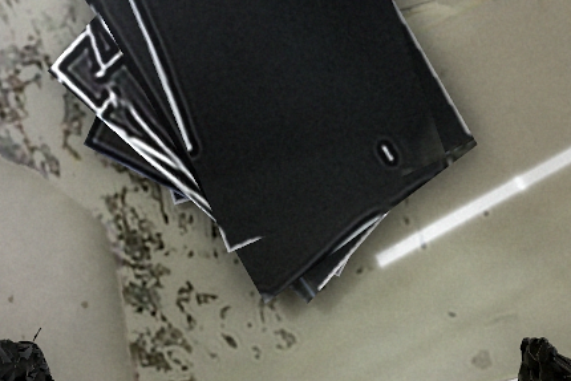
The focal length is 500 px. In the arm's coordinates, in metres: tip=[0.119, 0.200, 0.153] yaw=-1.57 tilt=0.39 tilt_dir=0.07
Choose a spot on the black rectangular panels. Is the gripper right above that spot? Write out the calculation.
Black rectangular panels: pixel (252, 13)
Where the gripper would land: (292, 283)
Gap right in the image ≈ -0.014 m
Gap up in the image ≈ 0.087 m
Image right, in the arm's axes = (cos(yaw), sin(yaw)) = (cos(-1.57), sin(-1.57)) = (0.001, -1.000)
Image up, in the arm's axes = (-sin(yaw), cos(yaw)) = (1.000, 0.001)
Move = gap right × image right + gap up × image up = -0.014 × (0.001, -1.000) + 0.087 × (1.000, 0.001) = (0.087, 0.014) m
Goal = tip + move = (0.119, 0.200) + (0.087, 0.014) = (0.206, 0.214) m
Length of the move = √(0.087² + 0.014²) = 0.088 m
Lined up (within 0.02 m)? 0.088 ≥ 0.02, so no
